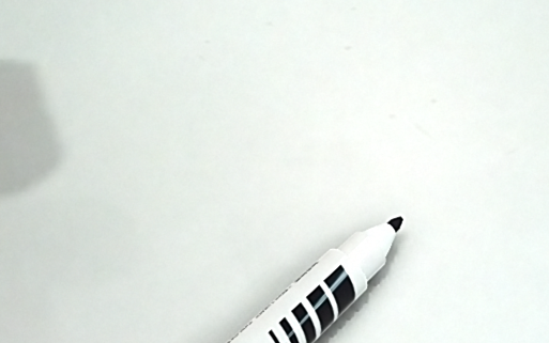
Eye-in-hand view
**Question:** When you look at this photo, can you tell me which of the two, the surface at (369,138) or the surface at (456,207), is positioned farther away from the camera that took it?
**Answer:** the surface at (369,138)

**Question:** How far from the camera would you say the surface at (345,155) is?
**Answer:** 0.210 m

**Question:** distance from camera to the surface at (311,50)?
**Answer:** 0.257 m

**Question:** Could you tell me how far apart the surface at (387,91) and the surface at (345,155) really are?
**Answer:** 0.038 m

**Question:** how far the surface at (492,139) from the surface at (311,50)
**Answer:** 0.089 m

